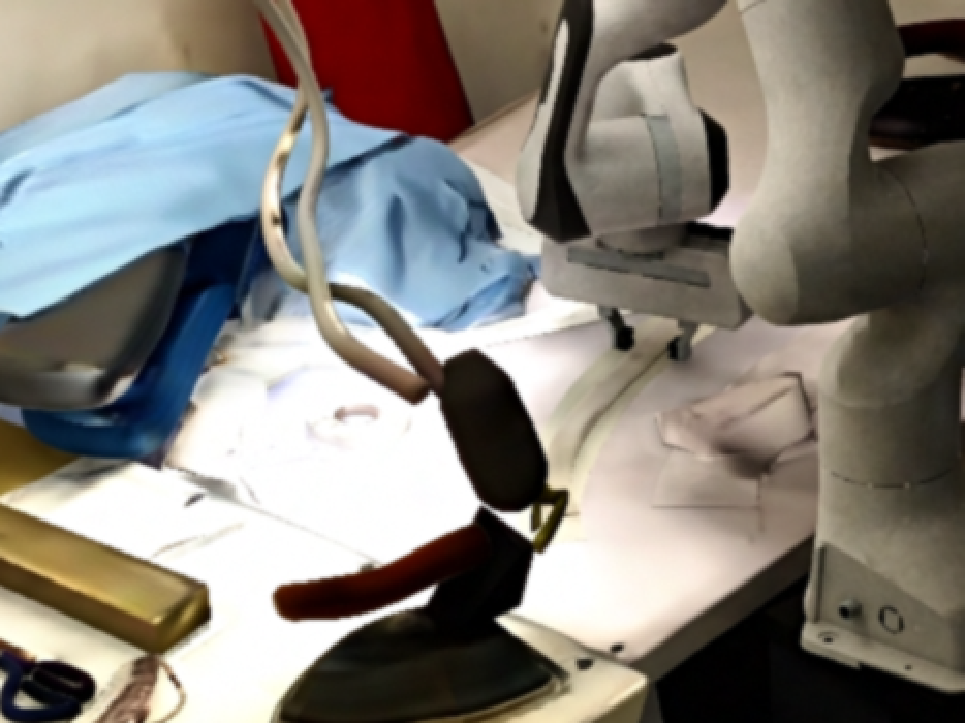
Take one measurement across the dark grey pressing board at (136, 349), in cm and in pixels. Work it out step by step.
True size ≈ 14.5 cm
Edge pixels: (103, 276), (172, 429)
Apparent size = √((172 - 103)² + (429 - 276)²) = 168 px
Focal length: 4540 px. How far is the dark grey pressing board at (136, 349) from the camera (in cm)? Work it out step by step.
Distance = focal length · true size / apparent size = 4540 · 14.5 / 168 = 391.8 cm
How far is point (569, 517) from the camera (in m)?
3.835
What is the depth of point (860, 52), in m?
3.433
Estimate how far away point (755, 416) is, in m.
3.951
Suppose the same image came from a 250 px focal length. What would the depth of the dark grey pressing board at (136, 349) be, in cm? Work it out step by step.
Distance = focal length · true size / apparent size = 250 · 14.5 / 168 = 21.6 cm
